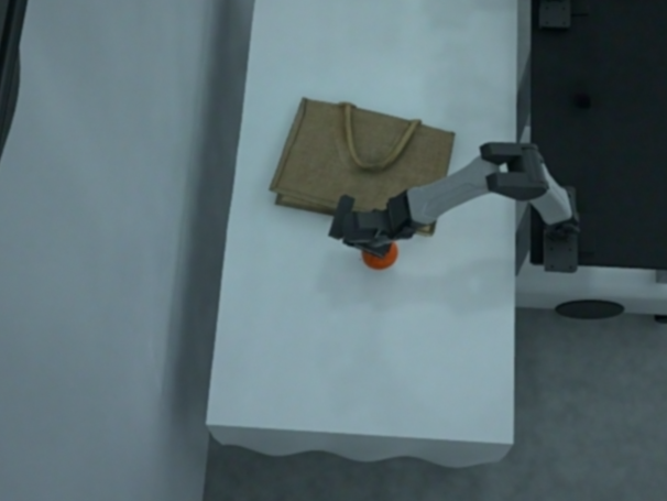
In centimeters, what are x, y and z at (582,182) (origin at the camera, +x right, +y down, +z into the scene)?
(56.5, -15.4, 221.1)

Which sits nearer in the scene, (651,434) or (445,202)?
(445,202)

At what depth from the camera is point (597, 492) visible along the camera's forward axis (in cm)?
277.1

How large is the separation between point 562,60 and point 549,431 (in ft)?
3.645

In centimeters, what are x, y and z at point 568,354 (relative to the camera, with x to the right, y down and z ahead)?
(70.4, 31.0, 290.8)

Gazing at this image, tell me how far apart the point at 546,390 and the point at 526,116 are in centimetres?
81.3

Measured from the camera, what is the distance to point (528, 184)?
1.763 meters

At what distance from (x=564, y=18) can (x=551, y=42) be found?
0.200 ft

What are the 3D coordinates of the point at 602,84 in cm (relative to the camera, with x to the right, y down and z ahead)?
(63.0, -38.9, 229.1)

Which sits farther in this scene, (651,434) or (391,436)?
(651,434)

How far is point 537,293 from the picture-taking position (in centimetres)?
273.9

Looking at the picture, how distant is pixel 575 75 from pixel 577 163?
8.92 inches

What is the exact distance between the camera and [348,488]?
2799 mm

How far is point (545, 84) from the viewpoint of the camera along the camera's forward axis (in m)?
2.296

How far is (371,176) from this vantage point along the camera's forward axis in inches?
89.22

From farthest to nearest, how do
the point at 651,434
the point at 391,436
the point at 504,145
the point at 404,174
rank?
the point at 651,434 > the point at 404,174 > the point at 391,436 > the point at 504,145

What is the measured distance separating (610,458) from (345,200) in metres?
1.315

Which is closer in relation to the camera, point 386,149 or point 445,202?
point 445,202

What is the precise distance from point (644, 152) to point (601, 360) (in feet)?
2.858

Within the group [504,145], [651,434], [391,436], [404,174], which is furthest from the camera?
[651,434]

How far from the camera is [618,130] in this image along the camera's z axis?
2250 millimetres

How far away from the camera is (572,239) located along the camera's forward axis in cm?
212.6

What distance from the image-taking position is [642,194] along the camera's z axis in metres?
2.196
